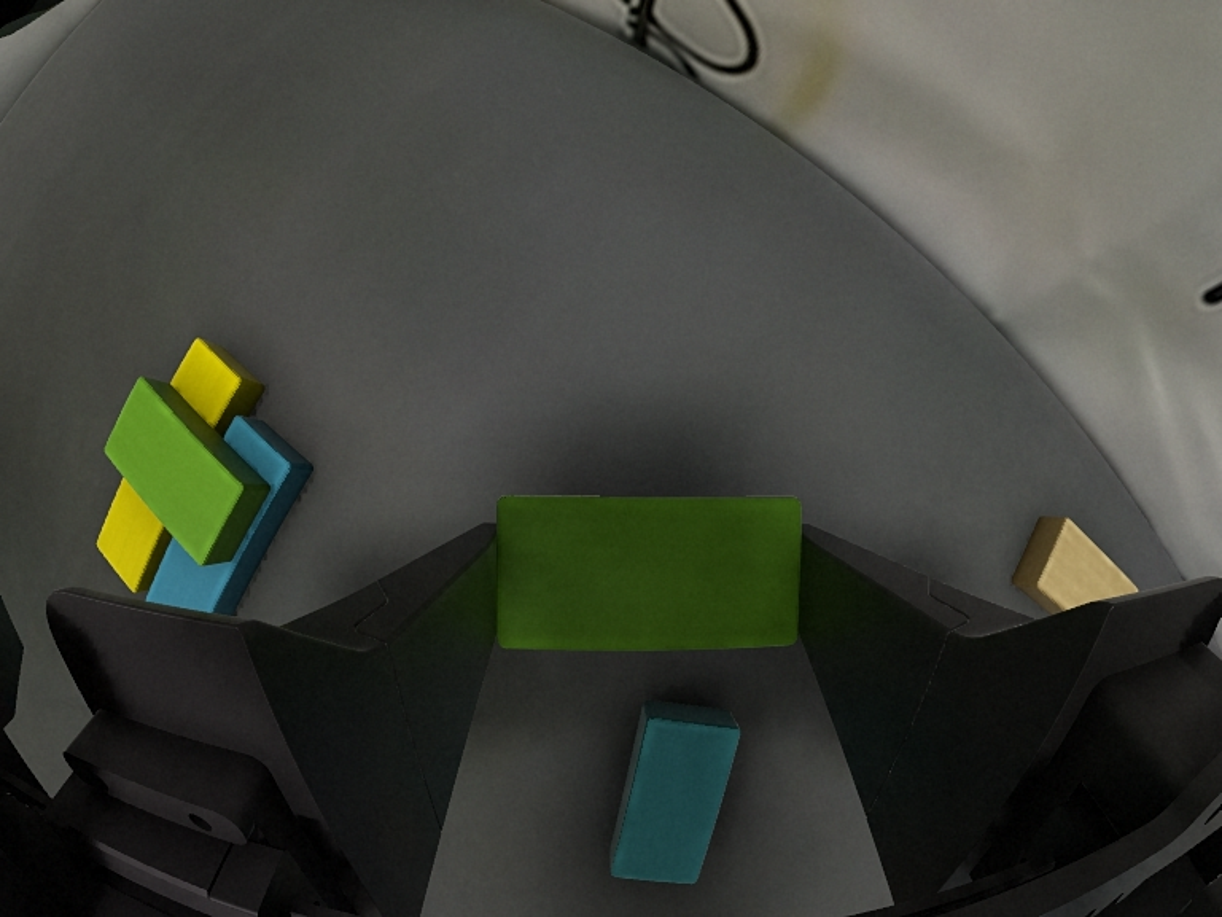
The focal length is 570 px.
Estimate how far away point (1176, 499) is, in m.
0.143
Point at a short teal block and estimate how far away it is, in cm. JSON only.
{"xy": [696, 757], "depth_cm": 13.8}
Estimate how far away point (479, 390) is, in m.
0.159
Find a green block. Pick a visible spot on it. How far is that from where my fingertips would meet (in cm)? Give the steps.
Where the fingertips would meet: at (640, 551), depth ≈ 11.0 cm
Green block: at (567, 556), depth ≈ 9.8 cm
Forward = object depth - fingertip depth = 9.8 - 11.0 = -1.2 cm
Right of the fingertips ≈ -1.3 cm
Down from the fingertips ≈ -0.1 cm
Total distance = √(forward² + right² + down²) = √((-1.2)² + (-1.3)² + (-0.1)²) = 1.8 cm
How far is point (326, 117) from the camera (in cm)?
16.5
